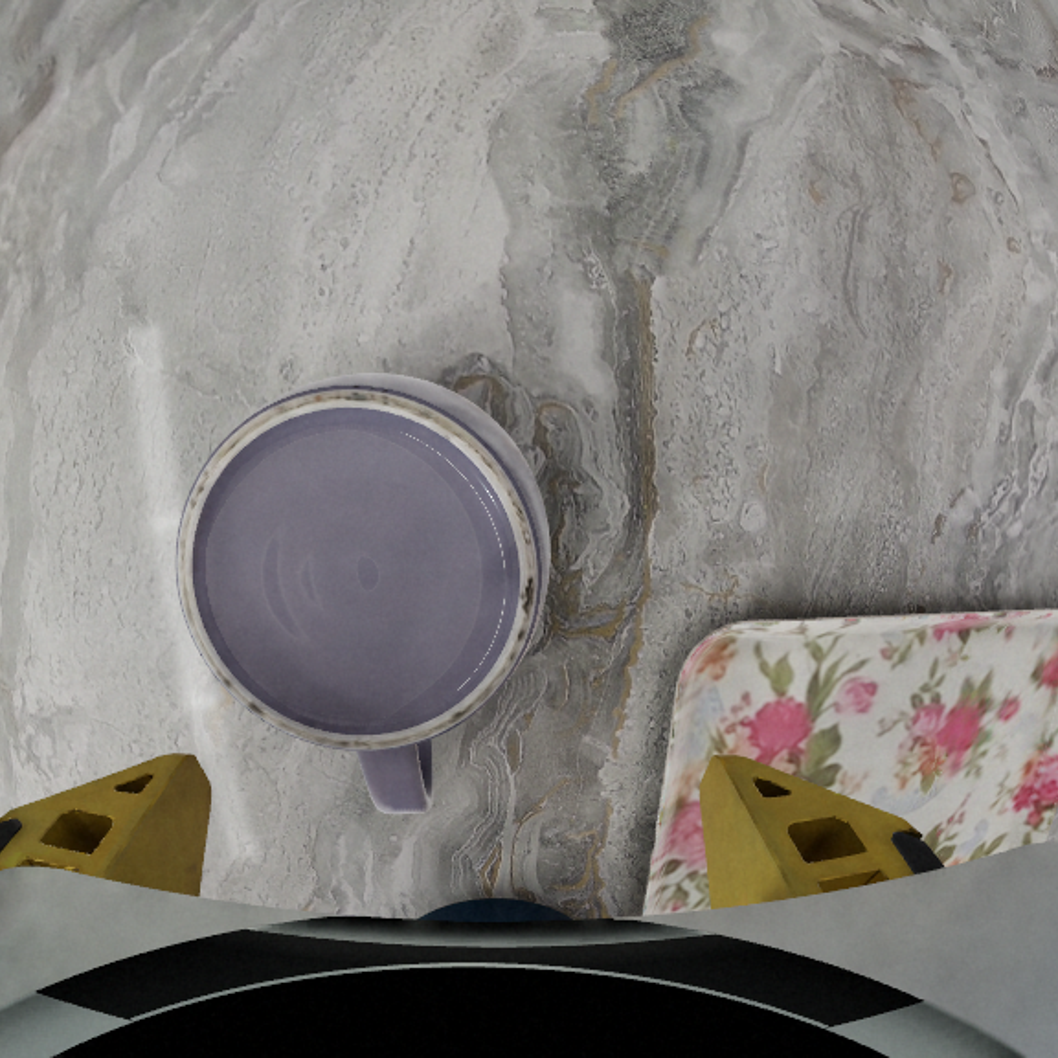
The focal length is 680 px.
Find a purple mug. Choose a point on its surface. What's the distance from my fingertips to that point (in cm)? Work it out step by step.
Where the fingertips would meet: pixel (449, 779), depth: about 11.6 cm
Purple mug: pixel (423, 518), depth: about 13.2 cm
Ahead = object depth - fingertip depth = 13.2 - 11.6 = 1.6 cm
Right of the fingertips: about -0.6 cm
Down from the fingertips: about -4.7 cm
Total distance = sqrt(ahead^2 + right^2 + down^2) = sqrt(1.6^2 + (-0.6)^2 + (-4.7)^2) = 5.0 cm
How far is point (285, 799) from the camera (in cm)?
22.9
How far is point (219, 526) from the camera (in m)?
0.130
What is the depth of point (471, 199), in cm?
20.2
